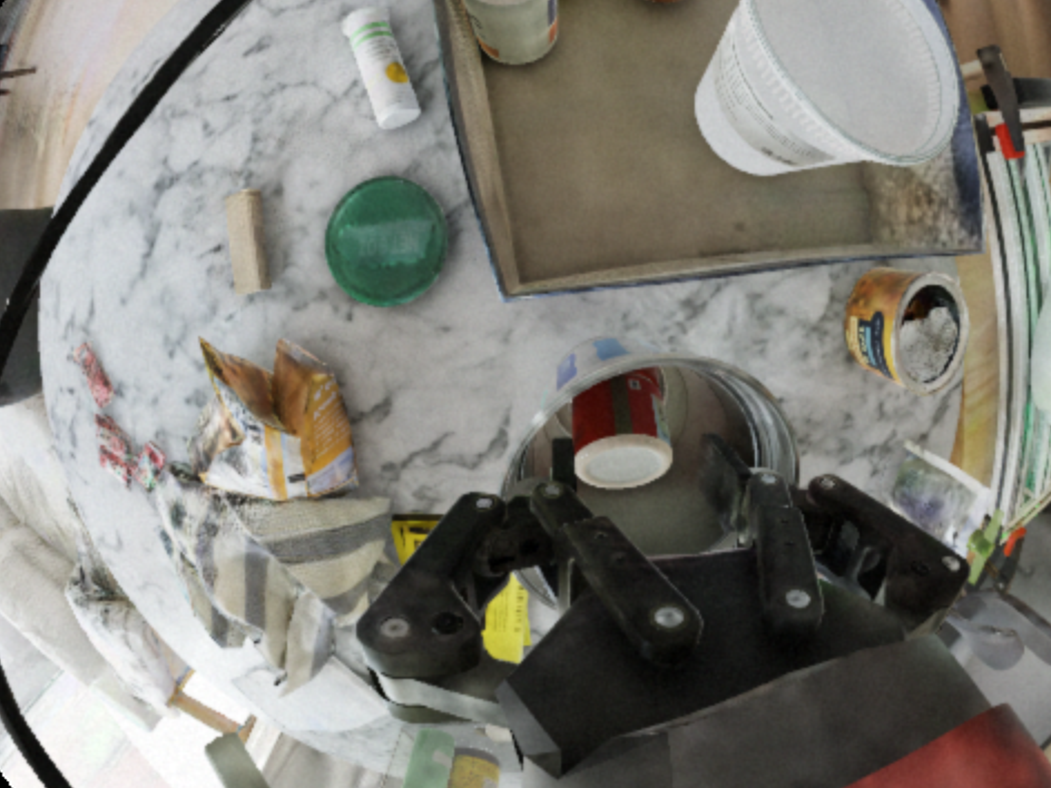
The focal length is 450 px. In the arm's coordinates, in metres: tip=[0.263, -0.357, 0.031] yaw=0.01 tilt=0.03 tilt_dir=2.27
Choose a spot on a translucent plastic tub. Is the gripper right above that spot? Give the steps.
Translucent plastic tub: at (847, 63)
Spot straight below the gripper: (629, 444)
Offset right in the image: about 0.147 m
Offset up in the image: about 0.204 m
Image right, in the arm's axes = (cos(yaw), sin(yaw)) = (cos(0.01), sin(0.01)) = (1.000, 0.010)
Image up, in the arm's axes = (-sin(yaw), cos(yaw)) = (-0.010, 1.000)
Move = offset right * image right + offset up * image up = 0.147 * (1.000, 0.010) + 0.204 * (-0.010, 1.000) = (0.145, 0.205) m
New position = tip + move = (0.263, -0.357) + (0.145, 0.205) = (0.408, -0.152) m
Length of the move = sqrt(0.145^2 + 0.205^2) = 0.251 m
Lined up (within 0.02 m)? 0.251 >= 0.02, so no
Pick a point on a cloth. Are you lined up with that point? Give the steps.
Cloth: at (301, 562)
Spot straight below the gripper: (629, 444)
Offset right in the image: about -0.206 m
Offset up in the image: about -0.119 m
Image right, in the arm's axes = (cos(yaw), sin(yaw)) = (cos(0.01), sin(0.01)) = (1.000, 0.010)
Image up, in the arm's axes = (-sin(yaw), cos(yaw)) = (-0.010, 1.000)
Move = offset right * image right + offset up * image up = -0.206 * (1.000, 0.010) + (-0.119) * (-0.010, 1.000) = (-0.205, -0.121) m
New position = tip + move = (0.263, -0.357) + (-0.205, -0.121) = (0.058, -0.478) m
Length of the move = sqrt((-0.205)^2 + (-0.121)^2) = 0.238 m
Lined up (within 0.02 m)? 0.238 >= 0.02, so no
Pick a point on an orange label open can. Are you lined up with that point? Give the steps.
Orange label open can: at (880, 308)
Spot straight below the gripper: (629, 444)
Offset right in the image: about 0.190 m
Offset up in the image: about 0.053 m
Image right, in the arm's axes = (cos(yaw), sin(yaw)) = (cos(0.01), sin(0.01)) = (1.000, 0.010)
Image up, in the arm's axes = (-sin(yaw), cos(yaw)) = (-0.010, 1.000)
Move = offset right * image right + offset up * image up = 0.190 * (1.000, 0.010) + 0.053 * (-0.010, 1.000) = (0.189, 0.055) m
New position = tip + move = (0.263, -0.357) + (0.189, 0.055) = (0.452, -0.302) m
Length of the move = sqrt(0.189^2 + 0.055^2) = 0.197 m
Lined up (within 0.02 m)? 0.197 >= 0.02, so no
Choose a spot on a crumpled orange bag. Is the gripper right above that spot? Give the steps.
Crumpled orange bag: at (219, 457)
Spot straight below the gripper: (629, 444)
Offset right in the image: about -0.259 m
Offset up in the image: about -0.042 m
Image right, in the arm's axes = (cos(yaw), sin(yaw)) = (cos(0.01), sin(0.01)) = (1.000, 0.010)
Image up, in the arm's axes = (-sin(yaw), cos(yaw)) = (-0.010, 1.000)
Move = offset right * image right + offset up * image up = -0.259 * (1.000, 0.010) + (-0.042) * (-0.010, 1.000) = (-0.259, -0.045) m
New position = tip + move = (0.263, -0.357) + (-0.259, -0.045) = (0.004, -0.402) m
Length of the move = sqrt((-0.259)^2 + (-0.045)^2) = 0.263 m
Lined up (within 0.02 m)? 0.263 >= 0.02, so no
